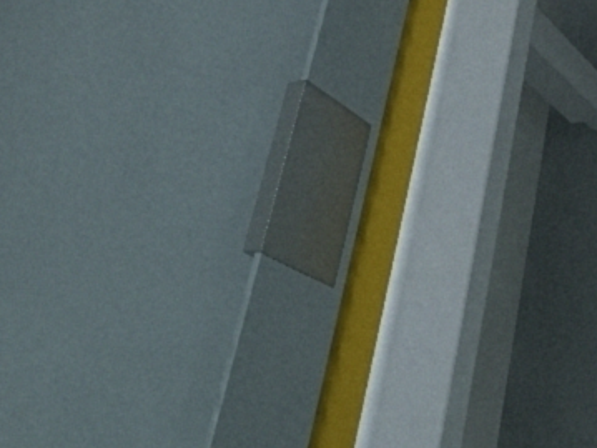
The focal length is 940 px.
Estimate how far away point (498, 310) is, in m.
1.017
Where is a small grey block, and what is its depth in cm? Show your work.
Location: (301, 230)
Edge pixels: (289, 266), (334, 98)
Size in pixels = √((334 − 289)² + (266 − 98)²) = 174 px
Actual size ≈ 3.2 cm
Depth = focal length × actual size ÷ size in pixels = 940 × 3.2 ÷ 174 = 17.3 cm
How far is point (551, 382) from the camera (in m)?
0.988
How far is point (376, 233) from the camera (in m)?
0.173
